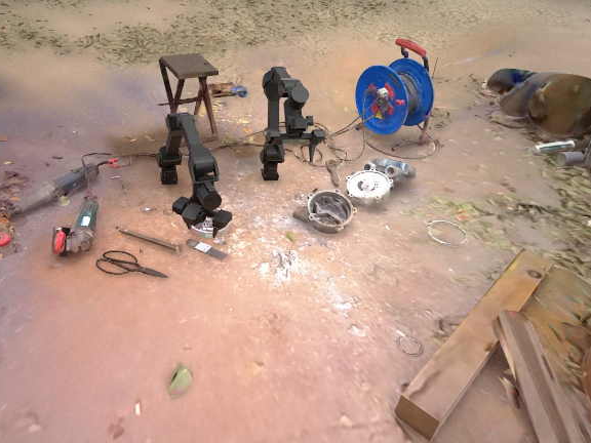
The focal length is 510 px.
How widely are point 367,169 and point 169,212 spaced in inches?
32.35

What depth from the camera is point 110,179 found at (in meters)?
1.920

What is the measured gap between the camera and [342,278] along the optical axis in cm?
162.9

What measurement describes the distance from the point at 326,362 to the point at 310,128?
137.7 centimetres

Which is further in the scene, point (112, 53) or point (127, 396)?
point (112, 53)

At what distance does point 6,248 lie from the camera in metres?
1.546

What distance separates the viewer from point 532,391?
1.249 meters

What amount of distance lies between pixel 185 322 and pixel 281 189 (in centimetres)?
76.9

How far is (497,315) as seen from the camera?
1463 mm

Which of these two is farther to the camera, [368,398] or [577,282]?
[577,282]

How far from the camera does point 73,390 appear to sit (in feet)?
3.918

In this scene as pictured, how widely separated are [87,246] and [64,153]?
658 millimetres

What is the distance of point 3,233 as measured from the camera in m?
1.582

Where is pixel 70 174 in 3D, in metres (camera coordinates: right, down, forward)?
(-0.810, -0.168, 1.799)

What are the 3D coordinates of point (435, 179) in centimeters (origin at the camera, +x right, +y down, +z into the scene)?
(59.3, -17.6, 220.0)

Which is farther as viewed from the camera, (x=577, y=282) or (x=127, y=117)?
(x=127, y=117)

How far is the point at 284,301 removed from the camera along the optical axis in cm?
151.5
